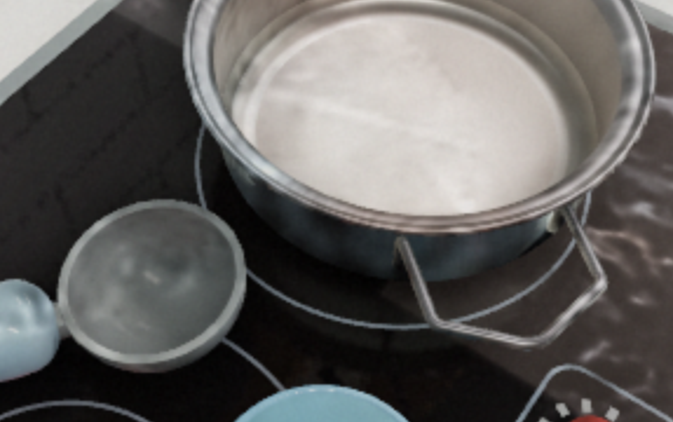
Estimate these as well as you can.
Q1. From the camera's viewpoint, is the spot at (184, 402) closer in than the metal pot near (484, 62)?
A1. yes

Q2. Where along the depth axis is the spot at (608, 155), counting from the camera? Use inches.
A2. 7.7 inches

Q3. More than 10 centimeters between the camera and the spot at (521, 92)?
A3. yes

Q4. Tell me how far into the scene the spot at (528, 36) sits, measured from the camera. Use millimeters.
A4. 250 millimeters

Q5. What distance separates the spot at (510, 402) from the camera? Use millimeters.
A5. 196 millimeters

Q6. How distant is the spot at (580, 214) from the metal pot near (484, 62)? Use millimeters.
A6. 49 millimeters

